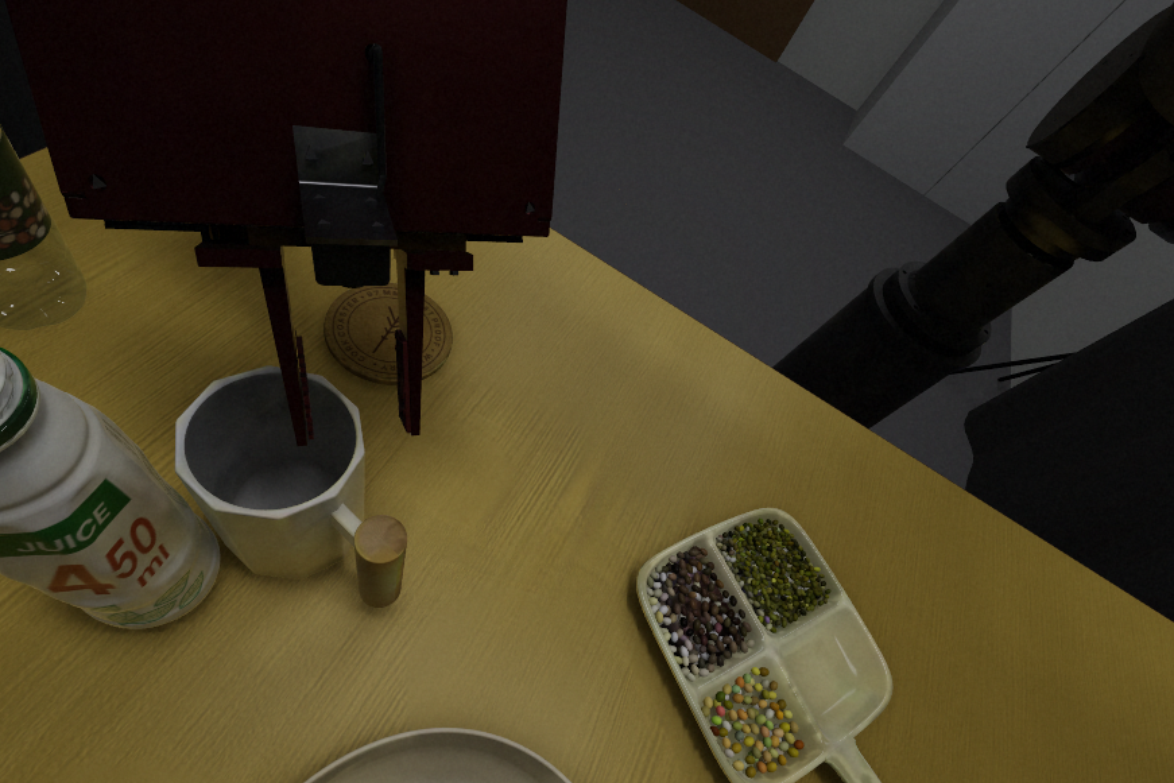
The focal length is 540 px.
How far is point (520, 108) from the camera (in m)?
0.197
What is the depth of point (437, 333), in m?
0.434
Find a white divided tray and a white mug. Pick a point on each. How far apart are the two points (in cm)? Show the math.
White divided tray: at (835, 667), depth: about 39.7 cm
White mug: at (291, 499), depth: about 34.2 cm
Gap across the image: about 39.7 cm
Depth gap = 39.7 - 34.2 = 5.5 cm
Distance = sqrt(gap across the image^2 + depth gap^2) = sqrt(39.7^2 + 5.5^2) = 40.1 cm
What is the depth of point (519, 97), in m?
0.196
